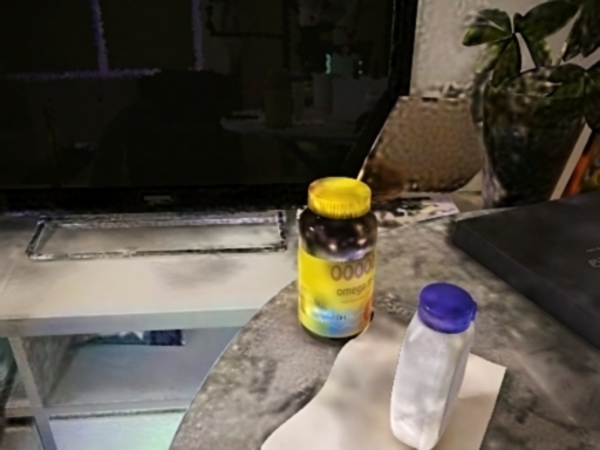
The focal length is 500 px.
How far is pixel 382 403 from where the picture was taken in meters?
0.45

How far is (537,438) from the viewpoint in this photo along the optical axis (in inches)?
16.58

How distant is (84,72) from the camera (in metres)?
0.88

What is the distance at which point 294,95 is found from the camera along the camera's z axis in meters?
0.93

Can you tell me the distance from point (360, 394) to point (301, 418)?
0.06m

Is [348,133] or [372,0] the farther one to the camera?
[348,133]

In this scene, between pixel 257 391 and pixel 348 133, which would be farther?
pixel 348 133

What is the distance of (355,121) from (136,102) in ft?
1.32

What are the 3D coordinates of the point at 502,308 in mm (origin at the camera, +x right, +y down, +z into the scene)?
(231, 96, 573)

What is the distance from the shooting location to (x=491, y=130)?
0.92m

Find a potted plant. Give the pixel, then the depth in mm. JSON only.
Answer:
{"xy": [530, 140], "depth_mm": 870}

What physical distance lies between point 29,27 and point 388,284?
0.73 metres

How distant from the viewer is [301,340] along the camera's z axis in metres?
0.52

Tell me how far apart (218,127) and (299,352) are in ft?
1.80

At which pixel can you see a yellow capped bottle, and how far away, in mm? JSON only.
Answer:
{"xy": [339, 254], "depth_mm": 461}

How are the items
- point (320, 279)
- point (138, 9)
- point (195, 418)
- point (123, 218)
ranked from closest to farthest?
point (195, 418) → point (320, 279) → point (138, 9) → point (123, 218)

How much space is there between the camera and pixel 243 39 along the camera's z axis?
34.56 inches

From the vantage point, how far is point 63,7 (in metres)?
0.83

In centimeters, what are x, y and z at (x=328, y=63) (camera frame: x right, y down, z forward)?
(5.2, -29.2, 90.8)
